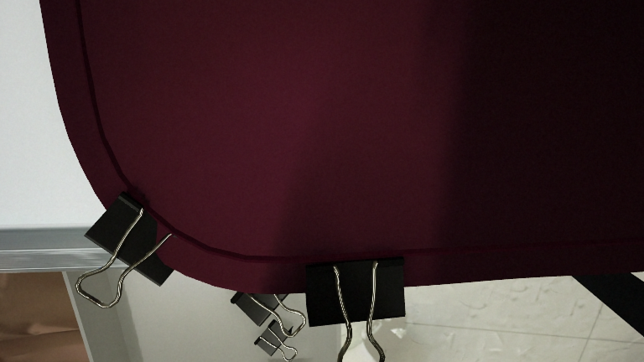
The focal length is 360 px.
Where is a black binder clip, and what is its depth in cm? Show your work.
Position in the image: (381, 298)
Opposite edges: (307, 311), (404, 308)
Size in the image = √((404 - 307)² + (311 - 308)²) = 97 px
Physical size ≈ 2.1 cm
Depth = focal length · physical size / size in the image = 360 · 2.1 / 97 = 7.8 cm
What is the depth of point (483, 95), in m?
0.079
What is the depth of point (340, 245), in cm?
7.9
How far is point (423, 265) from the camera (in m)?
0.079
